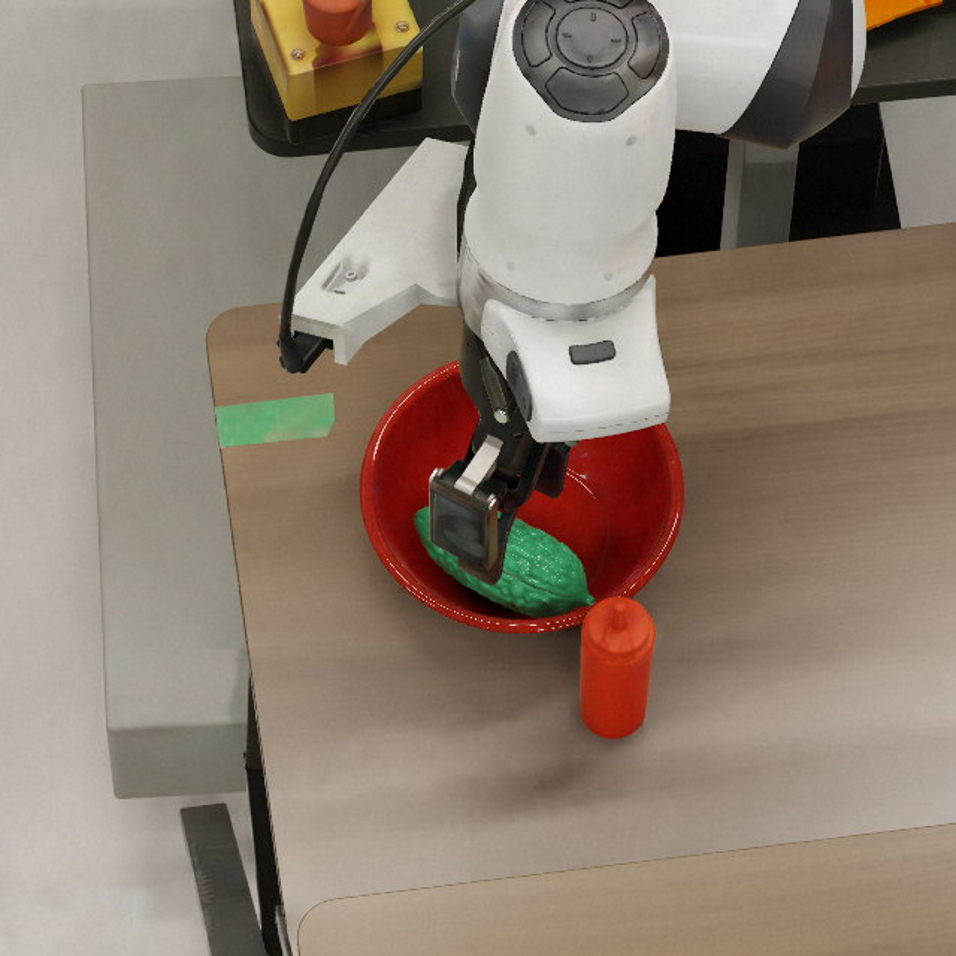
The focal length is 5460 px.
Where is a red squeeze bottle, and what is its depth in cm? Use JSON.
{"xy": [608, 656], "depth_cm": 259.8}
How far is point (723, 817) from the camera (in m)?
2.65
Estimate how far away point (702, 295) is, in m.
2.80
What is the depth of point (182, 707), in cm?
324.8
